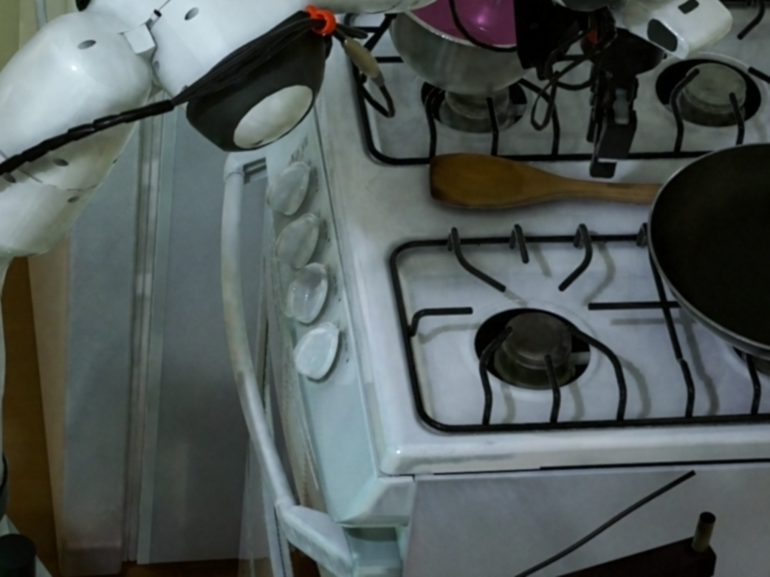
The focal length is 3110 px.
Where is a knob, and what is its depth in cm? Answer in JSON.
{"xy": [300, 237], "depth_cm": 283.5}
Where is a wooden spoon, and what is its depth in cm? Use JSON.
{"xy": [466, 174], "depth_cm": 283.6}
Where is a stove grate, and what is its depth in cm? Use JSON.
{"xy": [361, 97], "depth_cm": 291.4}
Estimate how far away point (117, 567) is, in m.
3.626
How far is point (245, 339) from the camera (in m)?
2.892
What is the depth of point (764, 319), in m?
2.682
